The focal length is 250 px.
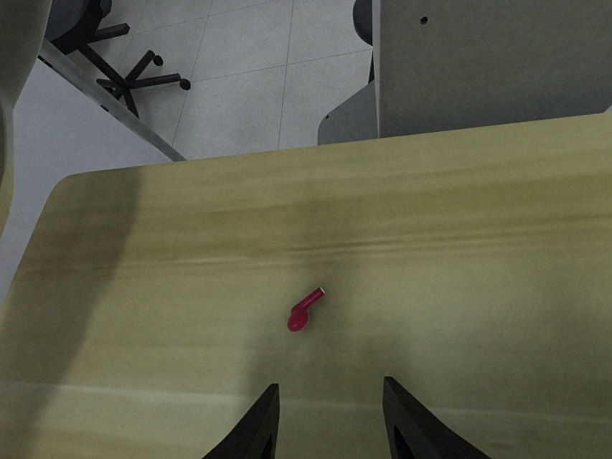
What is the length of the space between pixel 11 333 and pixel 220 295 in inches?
7.69

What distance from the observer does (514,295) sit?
0.470ft

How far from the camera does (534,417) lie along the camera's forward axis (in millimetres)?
123

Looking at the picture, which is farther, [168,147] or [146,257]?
[168,147]

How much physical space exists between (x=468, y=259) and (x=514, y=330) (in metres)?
0.05

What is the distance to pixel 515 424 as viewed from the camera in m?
0.12

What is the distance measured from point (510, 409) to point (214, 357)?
0.18 meters

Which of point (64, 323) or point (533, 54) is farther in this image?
point (64, 323)

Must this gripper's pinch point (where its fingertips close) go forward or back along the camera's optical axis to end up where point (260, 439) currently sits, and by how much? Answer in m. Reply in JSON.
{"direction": "back", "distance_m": 0.027}

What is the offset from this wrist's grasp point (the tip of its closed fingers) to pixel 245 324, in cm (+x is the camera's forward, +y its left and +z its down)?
(8.4, 5.2, 0.3)

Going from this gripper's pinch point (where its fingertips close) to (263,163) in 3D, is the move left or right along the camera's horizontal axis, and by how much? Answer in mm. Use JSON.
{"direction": "left", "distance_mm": 47}

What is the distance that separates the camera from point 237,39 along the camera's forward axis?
156.9 cm

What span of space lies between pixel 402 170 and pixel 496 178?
6.3cm

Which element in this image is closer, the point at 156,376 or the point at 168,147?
the point at 156,376

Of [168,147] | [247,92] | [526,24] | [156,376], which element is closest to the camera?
[526,24]

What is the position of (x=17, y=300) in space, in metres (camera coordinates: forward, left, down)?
(0.245, 0.258, 0.063)

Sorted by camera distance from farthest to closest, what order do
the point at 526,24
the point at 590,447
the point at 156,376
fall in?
1. the point at 156,376
2. the point at 526,24
3. the point at 590,447

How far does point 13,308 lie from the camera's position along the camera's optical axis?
0.24 metres

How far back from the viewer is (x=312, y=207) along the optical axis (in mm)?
199

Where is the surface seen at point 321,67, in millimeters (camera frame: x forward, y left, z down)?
(1305, -82, -836)

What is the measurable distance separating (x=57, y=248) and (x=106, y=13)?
145.1 centimetres

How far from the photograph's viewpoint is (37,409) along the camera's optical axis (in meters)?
0.20

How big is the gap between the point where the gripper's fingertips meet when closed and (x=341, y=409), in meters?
0.07

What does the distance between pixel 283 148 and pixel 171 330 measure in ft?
3.57

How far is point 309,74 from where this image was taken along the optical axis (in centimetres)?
130.8

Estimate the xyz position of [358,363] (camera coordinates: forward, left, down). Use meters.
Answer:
(0.154, -0.033, 0.082)

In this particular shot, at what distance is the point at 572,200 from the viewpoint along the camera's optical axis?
151 mm
